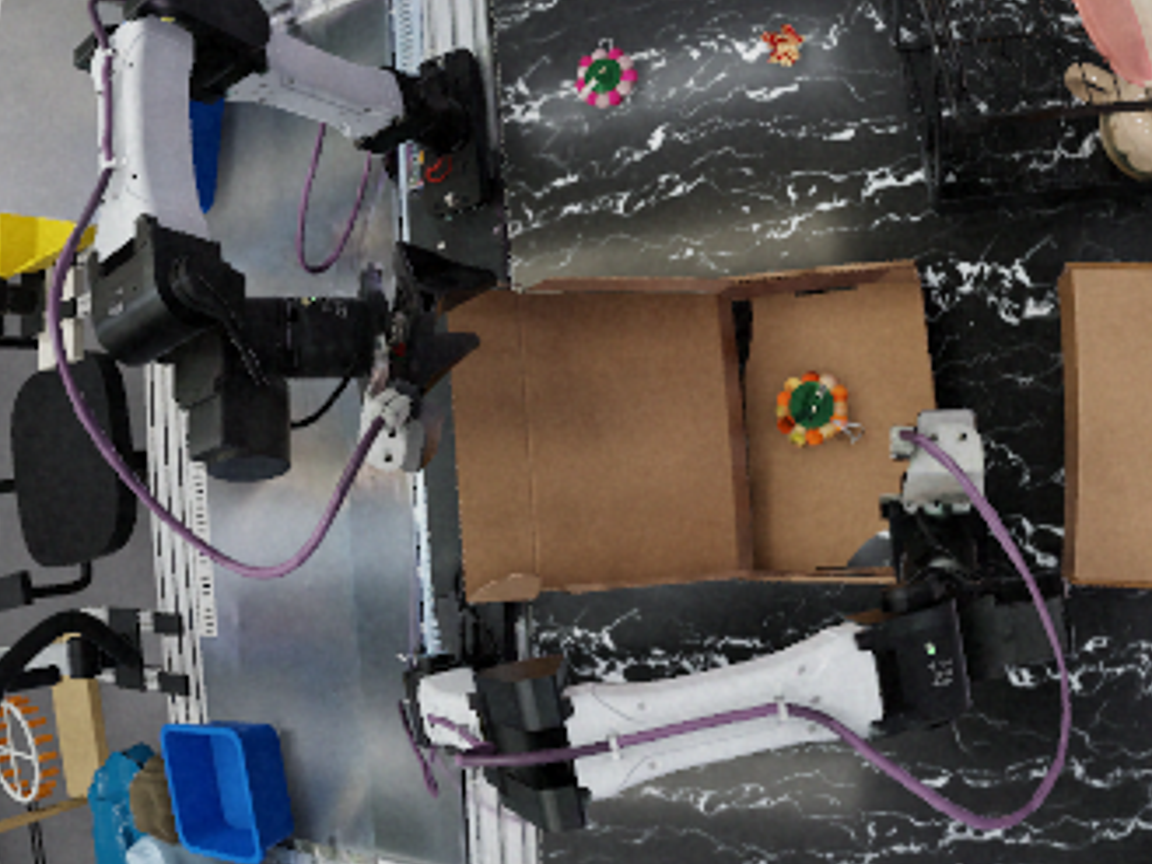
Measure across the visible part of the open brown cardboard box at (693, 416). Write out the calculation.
True size ≈ 25.8 cm
Opposite edges: (687, 276), (702, 580)
Size in pixels = √((702 − 687)² + (580 − 276)²) = 304 px
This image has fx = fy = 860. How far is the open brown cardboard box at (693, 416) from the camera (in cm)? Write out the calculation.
Depth = focal length × true size ÷ size in pixels = 860 × 25.8 ÷ 304 = 73.0 cm
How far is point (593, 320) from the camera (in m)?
0.703
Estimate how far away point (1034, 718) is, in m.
0.644
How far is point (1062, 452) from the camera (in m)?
0.618
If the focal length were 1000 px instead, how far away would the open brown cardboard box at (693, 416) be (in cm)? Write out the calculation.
Depth = focal length × true size ÷ size in pixels = 1000 × 25.8 ÷ 304 = 84.9 cm
